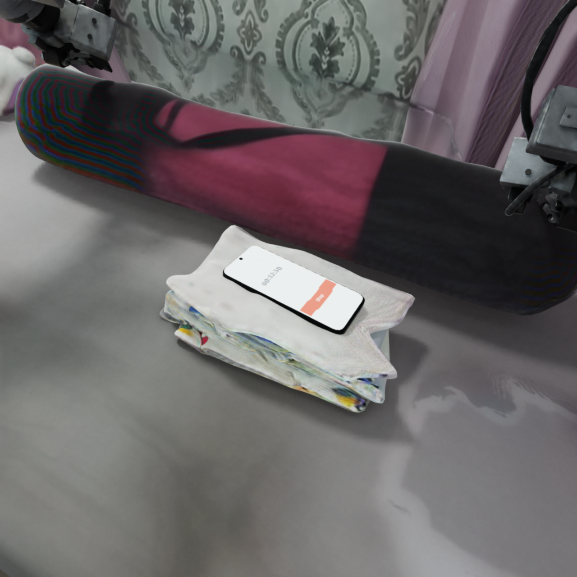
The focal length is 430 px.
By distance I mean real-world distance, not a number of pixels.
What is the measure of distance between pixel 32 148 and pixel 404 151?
58.9 cm

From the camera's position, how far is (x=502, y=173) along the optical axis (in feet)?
1.387

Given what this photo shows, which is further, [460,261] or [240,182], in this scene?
[240,182]

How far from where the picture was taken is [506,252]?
0.524 m

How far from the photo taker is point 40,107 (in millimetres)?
659

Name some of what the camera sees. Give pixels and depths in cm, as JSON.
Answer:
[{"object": "folded white cloth", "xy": [206, 290], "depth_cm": 49.0}, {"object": "long rounded cylinder", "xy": [301, 172], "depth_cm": 56.8}, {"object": "smartphone", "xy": [299, 292], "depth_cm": 48.9}]

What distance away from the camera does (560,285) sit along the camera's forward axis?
52.8 centimetres

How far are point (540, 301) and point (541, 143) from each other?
0.307 meters

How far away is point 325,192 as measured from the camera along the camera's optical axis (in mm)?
566

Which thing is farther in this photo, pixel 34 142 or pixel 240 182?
pixel 34 142

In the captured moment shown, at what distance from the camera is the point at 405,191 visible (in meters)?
0.550

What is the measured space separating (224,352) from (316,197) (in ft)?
0.764

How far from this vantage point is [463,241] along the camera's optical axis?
0.534m

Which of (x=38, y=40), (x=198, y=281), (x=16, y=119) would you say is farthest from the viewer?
(x=16, y=119)

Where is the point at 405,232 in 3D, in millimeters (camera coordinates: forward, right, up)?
(554, 150, 71)

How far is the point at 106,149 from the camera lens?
63.9 centimetres

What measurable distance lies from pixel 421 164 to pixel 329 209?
0.132 m

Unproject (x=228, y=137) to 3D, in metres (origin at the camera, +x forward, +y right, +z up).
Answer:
(0.607, -0.085, 0.212)
